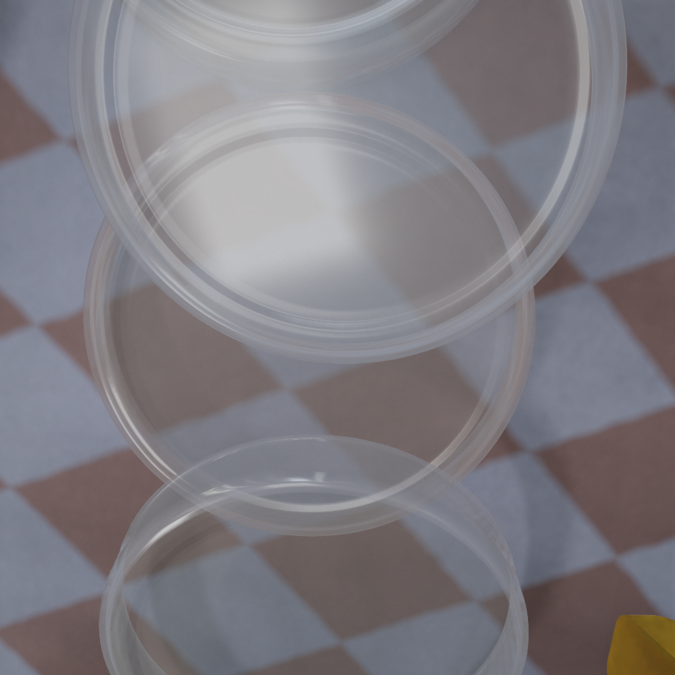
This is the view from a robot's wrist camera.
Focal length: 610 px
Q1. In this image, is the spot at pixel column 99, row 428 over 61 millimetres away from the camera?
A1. yes

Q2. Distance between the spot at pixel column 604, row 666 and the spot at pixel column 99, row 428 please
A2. about 127 millimetres

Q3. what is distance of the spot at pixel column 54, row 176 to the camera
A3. about 119 millimetres

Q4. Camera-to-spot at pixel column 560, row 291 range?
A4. about 122 millimetres

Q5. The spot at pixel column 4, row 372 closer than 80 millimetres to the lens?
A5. no

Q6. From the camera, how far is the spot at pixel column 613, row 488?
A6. about 131 millimetres

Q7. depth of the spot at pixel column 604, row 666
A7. about 141 millimetres

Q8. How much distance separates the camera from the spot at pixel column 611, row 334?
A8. about 124 millimetres

